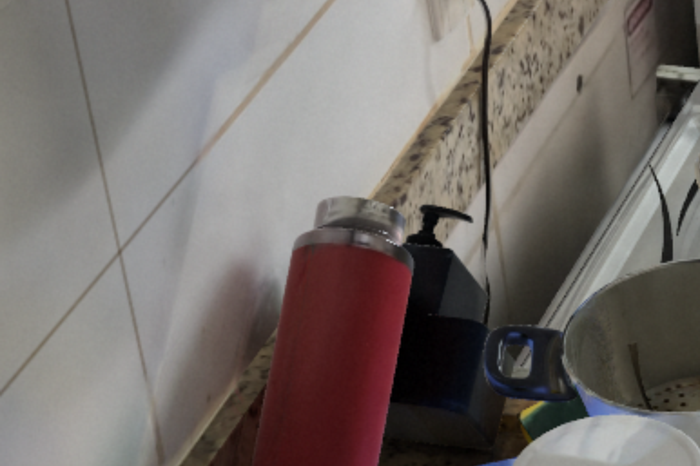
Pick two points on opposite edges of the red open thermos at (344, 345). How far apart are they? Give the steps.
Real size ≈ 8.7 cm
Opposite edges: (276, 332), (396, 355)
Size in pixels = √((396 - 276)² + (355 - 332)²) = 122 px
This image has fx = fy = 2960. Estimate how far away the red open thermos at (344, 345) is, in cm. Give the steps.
Distance from the camera = focal length · real size / size in pixels = 2960 · 8.7 / 122 = 211.1 cm
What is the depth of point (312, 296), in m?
2.096
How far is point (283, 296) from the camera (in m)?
2.127
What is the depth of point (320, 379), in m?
2.066
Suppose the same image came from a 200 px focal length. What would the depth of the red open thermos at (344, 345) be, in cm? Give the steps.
Distance from the camera = focal length · real size / size in pixels = 200 · 8.7 / 122 = 14.3 cm
